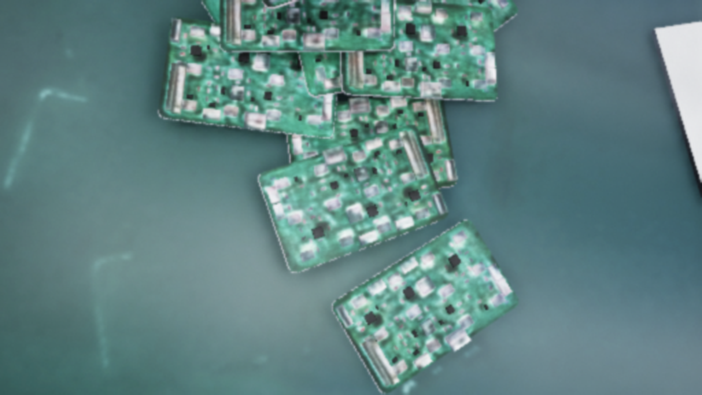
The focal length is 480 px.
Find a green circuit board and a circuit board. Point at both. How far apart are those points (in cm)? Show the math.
Green circuit board: pixel (438, 306), depth ≈ 20.9 cm
Circuit board: pixel (457, 52), depth ≈ 21.8 cm
Gap across the image ≈ 11.2 cm
Depth gap = 21.8 − 20.9 = 0.9 cm
Straight-line distance = √(gap across the image² + depth gap²) = √(11.2² + 0.9²) = 11.2 cm
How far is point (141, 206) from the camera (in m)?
0.200
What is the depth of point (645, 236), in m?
0.227
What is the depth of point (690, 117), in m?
0.234
